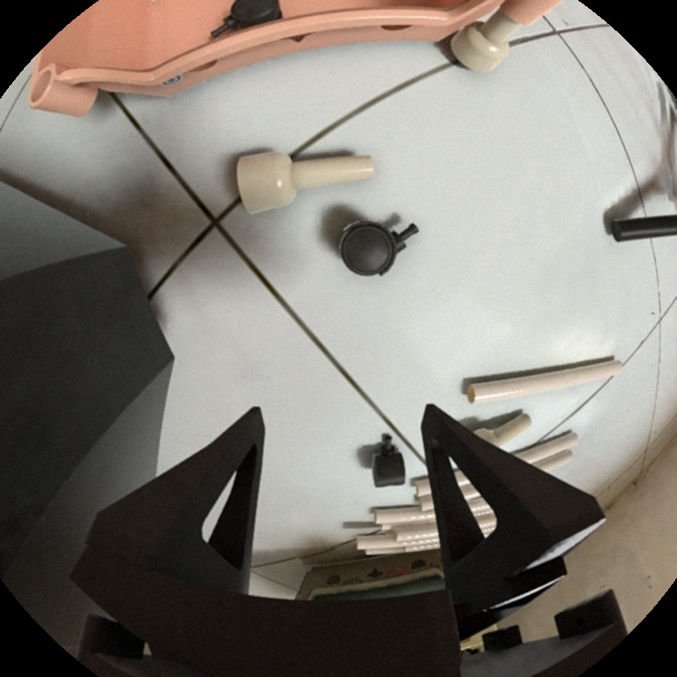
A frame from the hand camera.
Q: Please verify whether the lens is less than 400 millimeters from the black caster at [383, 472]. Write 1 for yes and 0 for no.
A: 1
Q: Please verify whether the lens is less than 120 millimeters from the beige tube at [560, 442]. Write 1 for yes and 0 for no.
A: 0
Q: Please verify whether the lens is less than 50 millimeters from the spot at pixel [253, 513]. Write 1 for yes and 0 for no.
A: 0
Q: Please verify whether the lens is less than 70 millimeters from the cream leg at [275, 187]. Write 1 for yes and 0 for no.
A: 0
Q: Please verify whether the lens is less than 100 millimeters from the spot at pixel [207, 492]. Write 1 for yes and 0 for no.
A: 1
